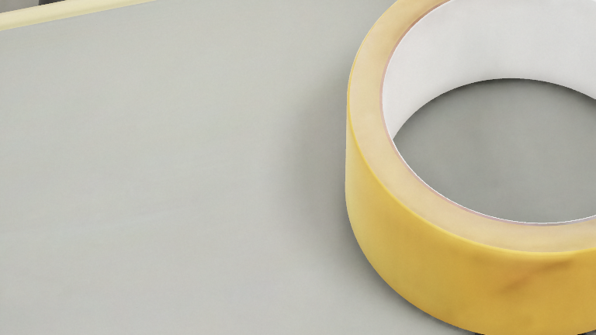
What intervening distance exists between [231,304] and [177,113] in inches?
2.55

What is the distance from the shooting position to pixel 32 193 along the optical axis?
1.744 feet

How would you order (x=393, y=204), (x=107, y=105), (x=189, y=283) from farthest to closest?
(x=107, y=105) → (x=189, y=283) → (x=393, y=204)

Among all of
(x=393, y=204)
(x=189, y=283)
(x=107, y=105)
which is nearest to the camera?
(x=393, y=204)

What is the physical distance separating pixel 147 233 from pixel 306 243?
1.66 inches

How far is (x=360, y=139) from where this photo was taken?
49.0cm

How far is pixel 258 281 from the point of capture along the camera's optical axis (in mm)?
514

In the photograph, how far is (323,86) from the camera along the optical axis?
1.813ft

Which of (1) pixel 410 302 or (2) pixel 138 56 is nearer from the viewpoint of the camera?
(1) pixel 410 302

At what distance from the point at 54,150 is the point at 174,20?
0.183ft

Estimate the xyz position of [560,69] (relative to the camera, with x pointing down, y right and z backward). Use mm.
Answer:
(-27, 73, -544)

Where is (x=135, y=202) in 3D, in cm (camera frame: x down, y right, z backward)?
(0.9, -4.4, -53.0)

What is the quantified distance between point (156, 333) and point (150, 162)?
55mm

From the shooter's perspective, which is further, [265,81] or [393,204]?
[265,81]

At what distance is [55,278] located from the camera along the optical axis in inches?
20.29

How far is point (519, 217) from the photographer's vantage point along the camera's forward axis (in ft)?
1.724

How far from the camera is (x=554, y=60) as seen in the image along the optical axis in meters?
0.542

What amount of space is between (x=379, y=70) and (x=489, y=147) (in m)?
0.051

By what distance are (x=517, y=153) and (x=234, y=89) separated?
0.266ft

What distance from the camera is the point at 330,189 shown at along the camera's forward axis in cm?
53.1

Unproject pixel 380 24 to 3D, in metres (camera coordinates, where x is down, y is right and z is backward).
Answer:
(-0.037, 0.022, -0.513)

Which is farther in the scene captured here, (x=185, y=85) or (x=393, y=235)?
(x=185, y=85)

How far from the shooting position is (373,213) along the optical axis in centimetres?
49.6
